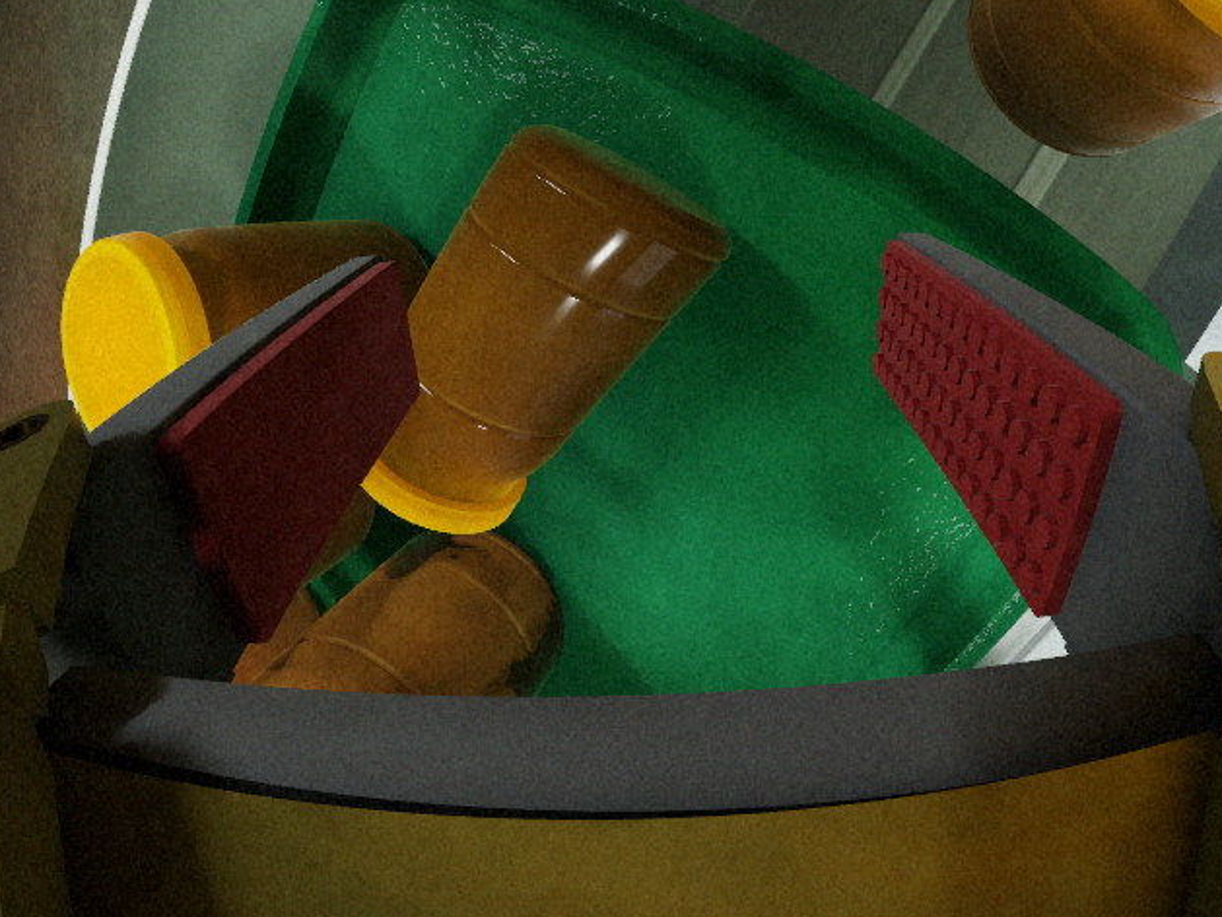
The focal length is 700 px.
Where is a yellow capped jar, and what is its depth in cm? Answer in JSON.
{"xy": [562, 298], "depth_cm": 15.6}
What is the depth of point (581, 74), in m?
0.188
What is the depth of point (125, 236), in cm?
12.1
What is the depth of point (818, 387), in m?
0.205
